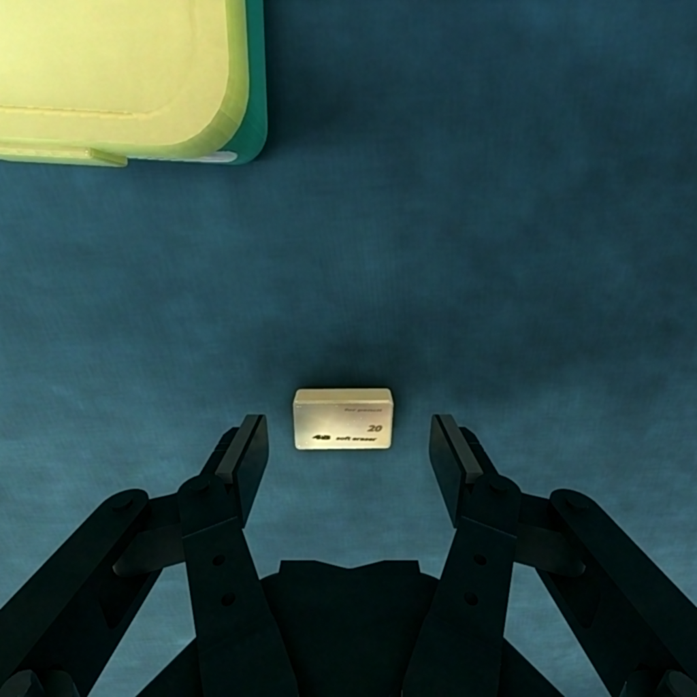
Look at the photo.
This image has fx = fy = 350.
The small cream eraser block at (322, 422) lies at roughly 15.3 cm from the camera.
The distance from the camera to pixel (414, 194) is 13.5 cm.
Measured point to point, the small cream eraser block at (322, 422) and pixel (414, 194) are 10.1 cm apart.
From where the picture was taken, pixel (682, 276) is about 14.6 cm away.
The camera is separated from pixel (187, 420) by 16.9 cm.
